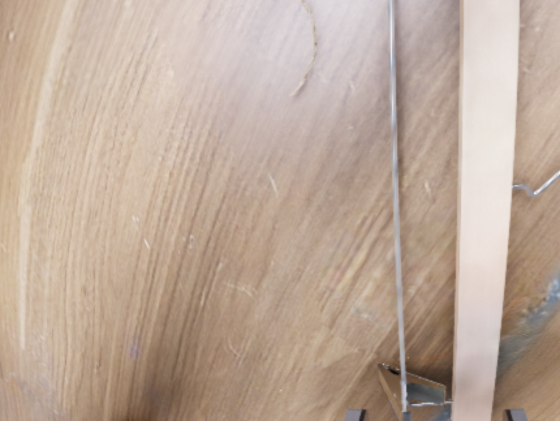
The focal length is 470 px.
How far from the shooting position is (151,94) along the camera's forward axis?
0.873 ft

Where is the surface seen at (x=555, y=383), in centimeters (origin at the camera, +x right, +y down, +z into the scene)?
(18.9, 12.4, 27.1)

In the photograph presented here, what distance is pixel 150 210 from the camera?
0.297m

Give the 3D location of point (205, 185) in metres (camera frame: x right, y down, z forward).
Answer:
(-0.045, -0.015, 0.279)

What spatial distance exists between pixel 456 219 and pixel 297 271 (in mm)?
101

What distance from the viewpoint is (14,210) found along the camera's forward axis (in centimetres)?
33.5

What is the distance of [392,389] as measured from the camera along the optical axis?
0.896ft

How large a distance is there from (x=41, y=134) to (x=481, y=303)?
30.8 cm

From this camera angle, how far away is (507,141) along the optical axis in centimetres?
20.7

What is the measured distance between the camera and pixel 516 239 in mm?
239

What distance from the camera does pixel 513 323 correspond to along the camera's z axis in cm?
26.1

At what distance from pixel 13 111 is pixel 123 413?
275 millimetres

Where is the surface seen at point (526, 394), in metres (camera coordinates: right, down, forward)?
(0.171, 0.133, 0.280)

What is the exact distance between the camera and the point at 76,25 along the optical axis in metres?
0.262

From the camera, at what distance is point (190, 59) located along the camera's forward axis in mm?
251

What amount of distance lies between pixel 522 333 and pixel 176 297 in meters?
0.236
